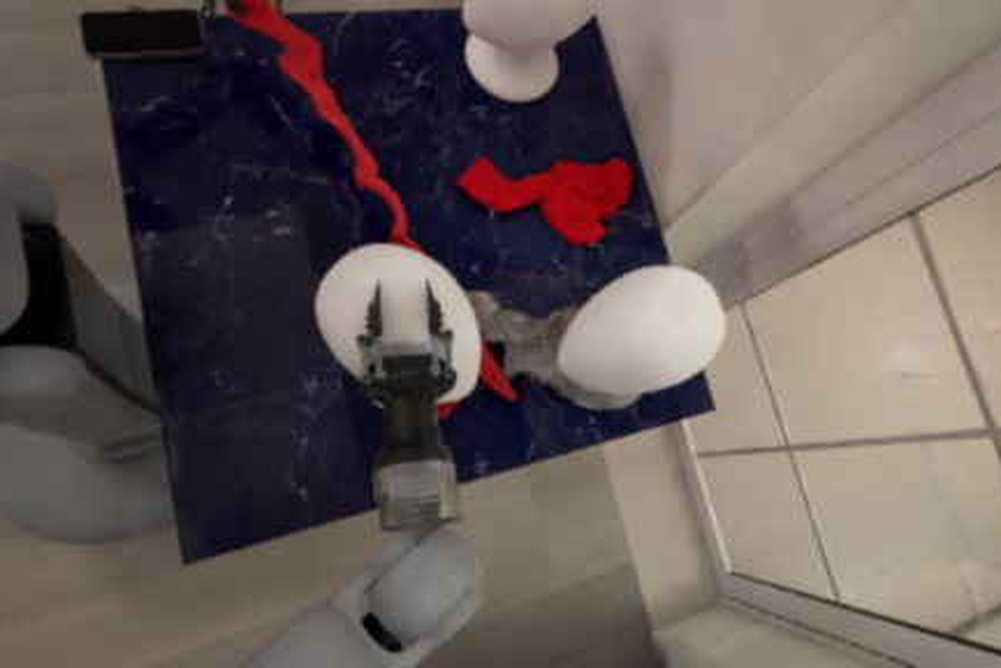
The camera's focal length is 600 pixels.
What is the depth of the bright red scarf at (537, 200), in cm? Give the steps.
Physical span: about 25.3 cm
Endpoints: (477, 199), (622, 202)
Span in the image = sqrt((622 - 477)^2 + (202 - 199)^2) = 145 px
Depth = focal length * physical span / span in the image = 600 * 25.3 / 145 = 104.7 cm
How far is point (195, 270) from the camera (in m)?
0.849
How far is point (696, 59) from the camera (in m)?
0.911
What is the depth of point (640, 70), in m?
1.074
